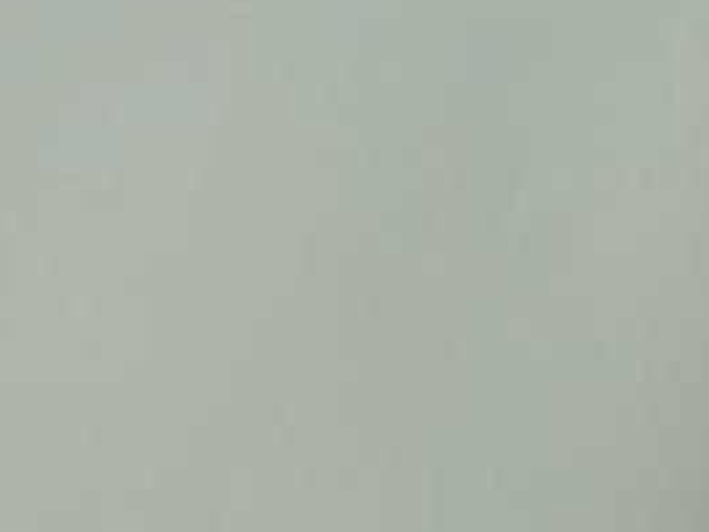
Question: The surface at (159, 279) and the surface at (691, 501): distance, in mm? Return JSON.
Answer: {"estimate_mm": 173}

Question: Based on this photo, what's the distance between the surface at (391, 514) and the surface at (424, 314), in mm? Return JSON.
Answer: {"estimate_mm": 37}

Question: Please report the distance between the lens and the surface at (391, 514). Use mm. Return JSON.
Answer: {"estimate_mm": 590}

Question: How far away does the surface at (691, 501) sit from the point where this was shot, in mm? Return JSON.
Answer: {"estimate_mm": 662}

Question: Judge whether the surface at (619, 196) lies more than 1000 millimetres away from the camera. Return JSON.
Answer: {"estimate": false}

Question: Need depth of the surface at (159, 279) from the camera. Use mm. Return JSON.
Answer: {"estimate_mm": 522}

